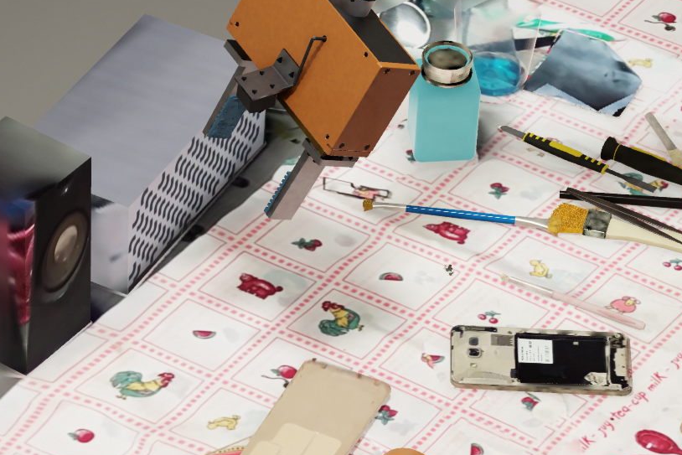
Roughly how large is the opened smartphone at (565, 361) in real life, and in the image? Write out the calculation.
True size ≈ 14.5 cm
Edge pixels: (450, 356), (631, 364)
Size in the image = √((631 - 450)² + (364 - 356)²) = 181 px
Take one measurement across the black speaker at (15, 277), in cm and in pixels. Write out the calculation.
True size ≈ 19.9 cm
Edge pixels: (15, 120), (15, 370)
Size in the image = 370 - 120 = 250 px
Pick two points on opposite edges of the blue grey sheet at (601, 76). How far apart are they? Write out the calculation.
True size ≈ 9.0 cm
Edge pixels: (544, 59), (640, 88)
Size in the image = √((640 - 544)² + (88 - 59)²) = 100 px
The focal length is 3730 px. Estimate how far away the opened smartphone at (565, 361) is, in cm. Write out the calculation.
Distance from the camera = focal length × true size / size in the image = 3730 × 14.5 / 181 = 298.8 cm
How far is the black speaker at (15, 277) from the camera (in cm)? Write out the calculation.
Distance from the camera = focal length × true size / size in the image = 3730 × 19.9 / 250 = 296.9 cm
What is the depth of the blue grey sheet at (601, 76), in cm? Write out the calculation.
Distance from the camera = focal length × true size / size in the image = 3730 × 9.0 / 100 = 335.7 cm
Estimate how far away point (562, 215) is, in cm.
313.3
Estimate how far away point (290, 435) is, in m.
2.916
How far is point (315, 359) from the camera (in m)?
2.981
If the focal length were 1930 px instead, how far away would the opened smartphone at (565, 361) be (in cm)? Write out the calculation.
Distance from the camera = focal length × true size / size in the image = 1930 × 14.5 / 181 = 154.6 cm
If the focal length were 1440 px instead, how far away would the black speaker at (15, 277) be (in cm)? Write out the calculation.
Distance from the camera = focal length × true size / size in the image = 1440 × 19.9 / 250 = 114.6 cm
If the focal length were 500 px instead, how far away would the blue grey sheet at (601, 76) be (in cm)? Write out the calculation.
Distance from the camera = focal length × true size / size in the image = 500 × 9.0 / 100 = 45.0 cm
